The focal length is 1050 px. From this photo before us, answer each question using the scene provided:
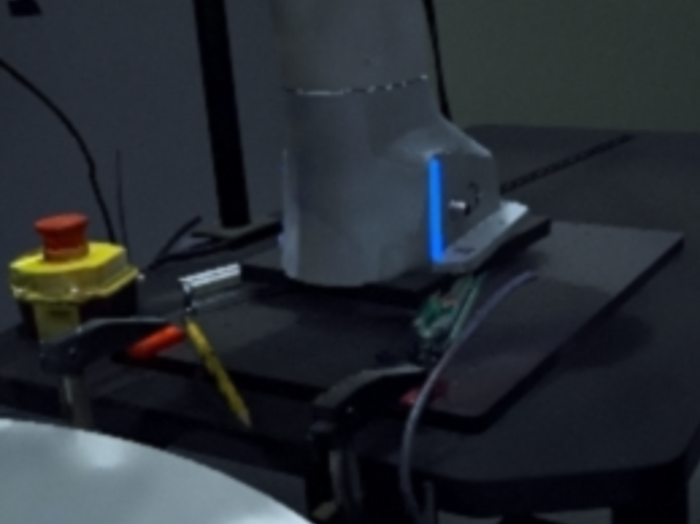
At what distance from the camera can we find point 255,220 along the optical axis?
42.81 inches

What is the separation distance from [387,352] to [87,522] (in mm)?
215

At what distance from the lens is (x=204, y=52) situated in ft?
3.322

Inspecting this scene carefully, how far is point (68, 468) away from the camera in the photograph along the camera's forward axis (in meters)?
0.673

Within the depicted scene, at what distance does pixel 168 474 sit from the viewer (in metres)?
0.651

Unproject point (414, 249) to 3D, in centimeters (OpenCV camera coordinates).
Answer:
(4.9, -0.9, 76.5)

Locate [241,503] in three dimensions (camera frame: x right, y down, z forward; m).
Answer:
(-0.059, 0.135, 0.608)

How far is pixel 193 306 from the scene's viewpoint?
0.833 m

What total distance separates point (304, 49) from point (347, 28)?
0.119ft

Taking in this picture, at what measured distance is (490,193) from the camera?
861mm

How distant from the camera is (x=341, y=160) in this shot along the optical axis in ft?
2.469

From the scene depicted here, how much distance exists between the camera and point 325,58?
2.403ft

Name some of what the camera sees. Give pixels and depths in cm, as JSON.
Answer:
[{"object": "yellow emergency stop button", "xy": [52, 303], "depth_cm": 83.0}]
